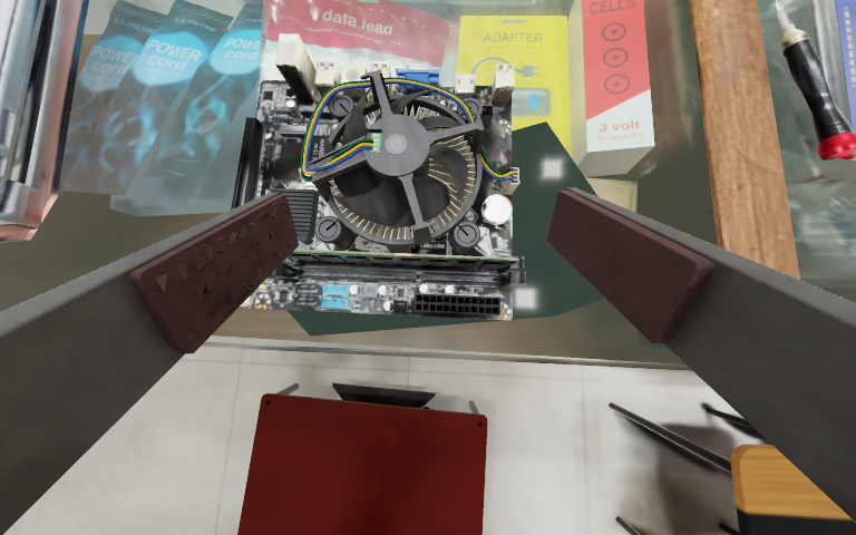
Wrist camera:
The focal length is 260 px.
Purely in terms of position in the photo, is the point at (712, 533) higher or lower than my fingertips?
Lower.
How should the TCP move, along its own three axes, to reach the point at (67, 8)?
0.271m left, 0.106m up, 0.184m forward.
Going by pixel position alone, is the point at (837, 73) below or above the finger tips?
Above.
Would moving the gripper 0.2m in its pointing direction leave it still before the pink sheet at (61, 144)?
Nope.
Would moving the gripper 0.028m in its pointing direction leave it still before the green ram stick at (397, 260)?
Yep.
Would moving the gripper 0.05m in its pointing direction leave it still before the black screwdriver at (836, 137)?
Yep.
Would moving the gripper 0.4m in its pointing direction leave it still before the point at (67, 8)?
Nope.
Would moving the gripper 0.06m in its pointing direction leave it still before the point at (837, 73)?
Yep.
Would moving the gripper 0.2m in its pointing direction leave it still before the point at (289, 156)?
Nope.
